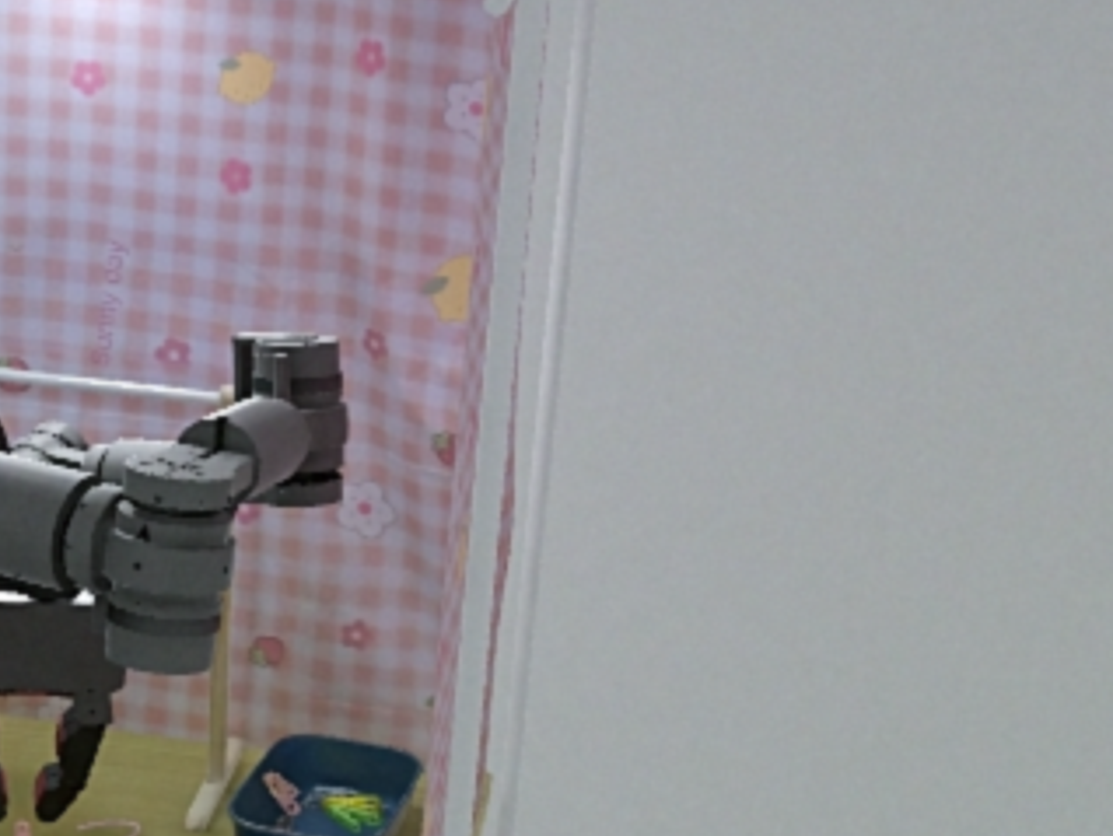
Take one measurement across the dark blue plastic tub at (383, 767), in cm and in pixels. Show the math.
Actual size ≈ 18.0 cm
Opposite edges: (234, 793), (398, 826)
Size in the image = sqrt((398 - 234)^2 + (826 - 793)^2) = 167 px
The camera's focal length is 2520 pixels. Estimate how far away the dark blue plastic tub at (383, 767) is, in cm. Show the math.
Depth = focal length * actual size / size in the image = 2520 * 18.0 / 167 = 271.6 cm
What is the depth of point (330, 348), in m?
2.149
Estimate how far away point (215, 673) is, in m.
2.739
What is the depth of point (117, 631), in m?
1.903
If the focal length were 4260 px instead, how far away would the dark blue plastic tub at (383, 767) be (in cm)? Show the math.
Depth = focal length * actual size / size in the image = 4260 * 18.0 / 167 = 459.2 cm
